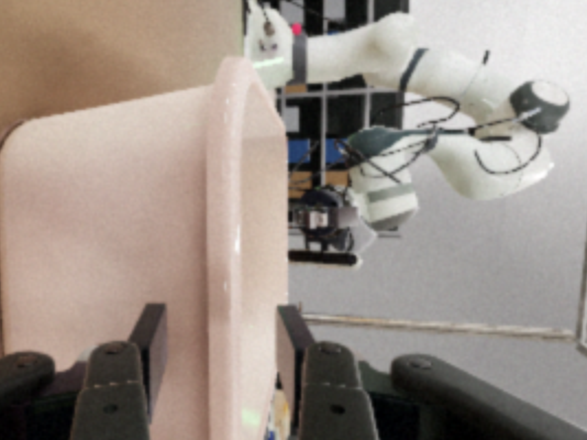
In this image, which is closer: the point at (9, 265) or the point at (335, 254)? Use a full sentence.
Between the point at (335, 254) and the point at (9, 265), the nearer to the camera turns out to be the point at (9, 265).
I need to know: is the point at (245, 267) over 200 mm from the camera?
Yes
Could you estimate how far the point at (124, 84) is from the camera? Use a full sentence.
Measured from the camera, the point at (124, 84) is 333 mm away.
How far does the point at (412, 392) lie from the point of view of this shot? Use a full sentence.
The point at (412, 392) appears at a camera distance of 89 mm.
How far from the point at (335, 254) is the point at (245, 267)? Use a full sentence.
The estimated distance from the point at (335, 254) to the point at (245, 267) is 215 mm.
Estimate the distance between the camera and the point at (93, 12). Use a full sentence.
The camera's distance to the point at (93, 12) comes out to 280 mm.
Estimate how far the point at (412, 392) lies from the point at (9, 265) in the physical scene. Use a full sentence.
Measured in 3D, the distance from the point at (9, 265) to the point at (412, 392) is 202 mm.
